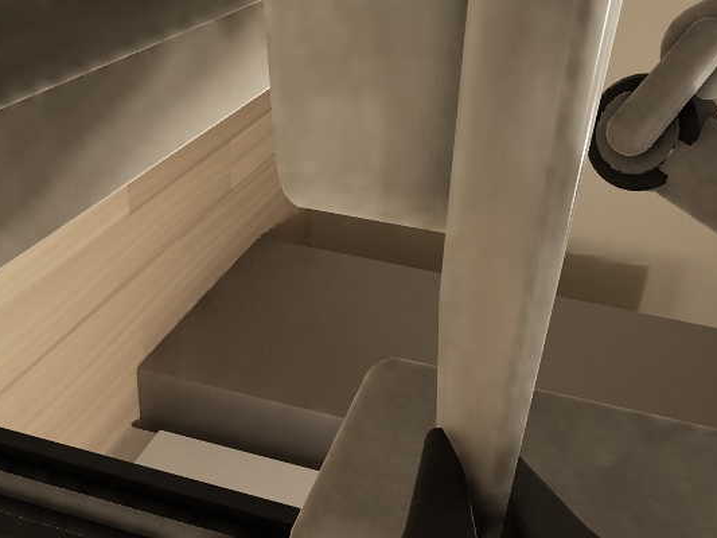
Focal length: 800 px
* **lens-to-surface at [495, 18] distance:** 76 mm
* **depth diff the surface at [576, 492] - the surface at [534, 14]:** 335 mm
* **range to the surface at [357, 191]:** 128 mm
* **range to the surface at [507, 353]:** 79 mm
* **more distant: the surface at [463, 215] or the surface at [655, 125]:** the surface at [655, 125]
